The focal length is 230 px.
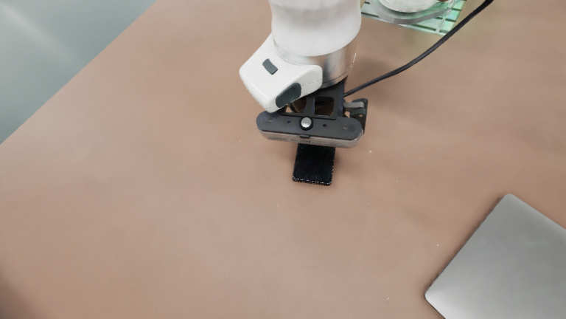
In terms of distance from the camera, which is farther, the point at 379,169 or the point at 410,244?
the point at 379,169

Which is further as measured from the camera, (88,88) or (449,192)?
(88,88)

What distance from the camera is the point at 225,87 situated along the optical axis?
547mm

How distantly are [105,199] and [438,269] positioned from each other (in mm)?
615

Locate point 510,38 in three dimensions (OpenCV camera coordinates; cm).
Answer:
(48.0, -25.4, 48.5)

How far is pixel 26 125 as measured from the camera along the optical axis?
59.5cm

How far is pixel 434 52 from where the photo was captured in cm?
50.0

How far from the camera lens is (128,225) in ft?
1.441

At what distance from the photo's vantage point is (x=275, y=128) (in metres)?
0.257

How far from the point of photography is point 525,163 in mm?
381

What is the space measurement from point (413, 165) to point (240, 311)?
375 mm

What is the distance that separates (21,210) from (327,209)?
25.24 inches

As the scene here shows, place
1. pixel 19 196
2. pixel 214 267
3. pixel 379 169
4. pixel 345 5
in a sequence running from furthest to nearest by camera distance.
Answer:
1. pixel 19 196
2. pixel 379 169
3. pixel 214 267
4. pixel 345 5

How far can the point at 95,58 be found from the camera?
2.184 ft

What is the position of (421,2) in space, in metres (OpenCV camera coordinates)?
(0.304, -0.342, 0.502)

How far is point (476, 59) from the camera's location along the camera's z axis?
1.563ft

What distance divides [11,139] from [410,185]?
929mm

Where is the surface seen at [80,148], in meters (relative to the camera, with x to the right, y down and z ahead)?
(-0.472, -0.027, 0.536)

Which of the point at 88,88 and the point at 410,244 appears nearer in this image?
the point at 410,244

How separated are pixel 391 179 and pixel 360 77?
0.776 ft

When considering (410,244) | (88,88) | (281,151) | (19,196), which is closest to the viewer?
(410,244)

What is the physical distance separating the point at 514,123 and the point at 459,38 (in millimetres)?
223

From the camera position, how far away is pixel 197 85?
56.3cm
